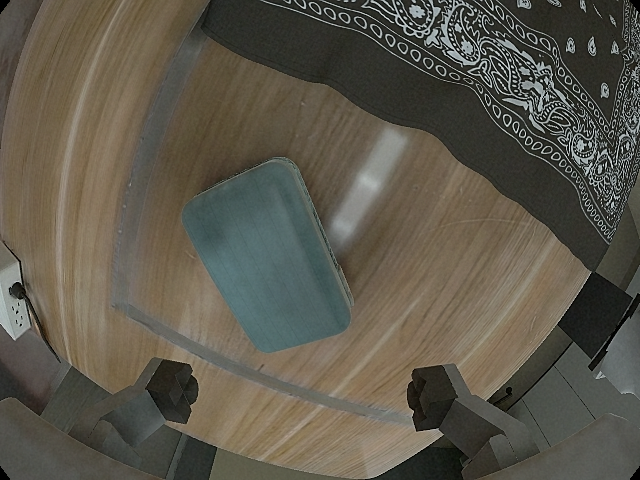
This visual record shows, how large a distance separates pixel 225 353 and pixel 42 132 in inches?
11.93

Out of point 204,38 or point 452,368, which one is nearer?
point 452,368

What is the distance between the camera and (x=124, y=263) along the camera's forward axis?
0.20 m

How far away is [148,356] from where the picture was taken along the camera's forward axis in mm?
243

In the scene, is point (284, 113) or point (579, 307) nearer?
point (284, 113)

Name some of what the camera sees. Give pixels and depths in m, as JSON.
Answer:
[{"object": "teal container", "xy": [254, 254], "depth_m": 0.145}, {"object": "white power strip", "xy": [22, 311], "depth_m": 0.217}]

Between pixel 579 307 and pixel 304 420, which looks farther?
pixel 579 307

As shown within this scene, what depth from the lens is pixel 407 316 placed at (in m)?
0.22

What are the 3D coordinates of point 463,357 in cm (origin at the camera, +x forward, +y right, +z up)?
(24.1, 15.3, -12.5)

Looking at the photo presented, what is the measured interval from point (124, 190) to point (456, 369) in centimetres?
24.6

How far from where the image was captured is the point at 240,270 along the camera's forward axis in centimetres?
14.8

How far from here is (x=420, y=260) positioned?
0.20 m

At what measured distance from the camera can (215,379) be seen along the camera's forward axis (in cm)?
25.0

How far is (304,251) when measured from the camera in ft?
0.48

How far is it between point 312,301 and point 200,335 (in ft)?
0.46

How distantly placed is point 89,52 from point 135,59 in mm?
65

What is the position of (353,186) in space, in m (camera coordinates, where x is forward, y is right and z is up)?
(0.182, 0.023, 0.037)

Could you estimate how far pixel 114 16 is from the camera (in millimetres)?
124
